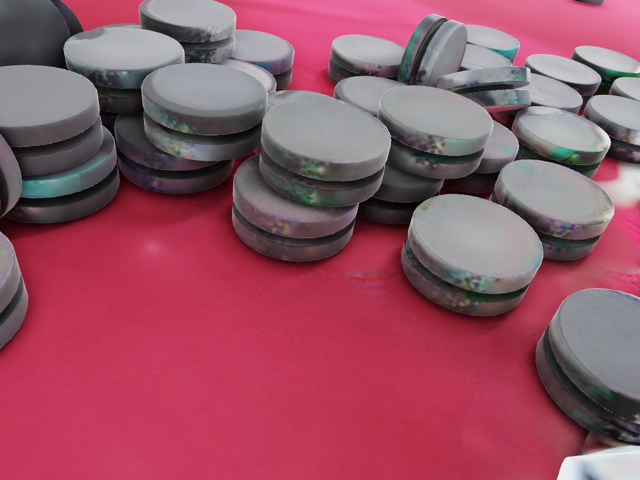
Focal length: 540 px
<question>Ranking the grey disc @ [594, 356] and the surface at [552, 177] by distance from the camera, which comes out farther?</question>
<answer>the surface at [552, 177]</answer>
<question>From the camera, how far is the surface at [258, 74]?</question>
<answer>18.7 centimeters</answer>
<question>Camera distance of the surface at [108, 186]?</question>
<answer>14.0 centimeters</answer>
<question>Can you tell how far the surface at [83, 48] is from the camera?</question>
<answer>15.3 centimeters</answer>
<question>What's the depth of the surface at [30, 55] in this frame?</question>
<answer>15.1 centimeters</answer>
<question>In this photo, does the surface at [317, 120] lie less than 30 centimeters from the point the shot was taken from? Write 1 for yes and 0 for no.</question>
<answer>1</answer>
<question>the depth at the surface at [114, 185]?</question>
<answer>14.3 centimeters</answer>
